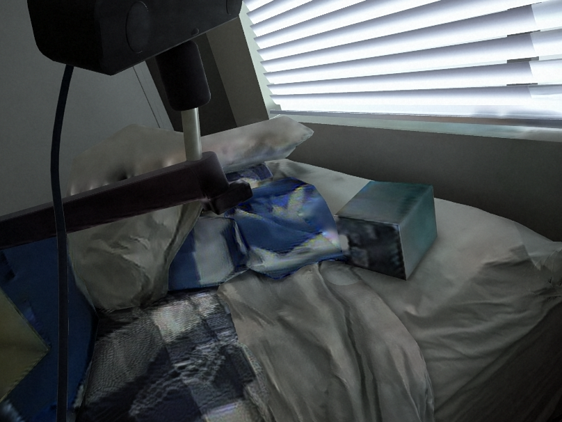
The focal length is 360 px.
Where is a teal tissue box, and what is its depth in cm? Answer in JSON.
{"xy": [387, 210], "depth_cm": 57.1}
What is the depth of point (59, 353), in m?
0.17
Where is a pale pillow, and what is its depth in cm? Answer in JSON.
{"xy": [241, 144], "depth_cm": 103.5}
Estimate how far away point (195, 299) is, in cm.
69.9
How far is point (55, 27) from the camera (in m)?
0.13
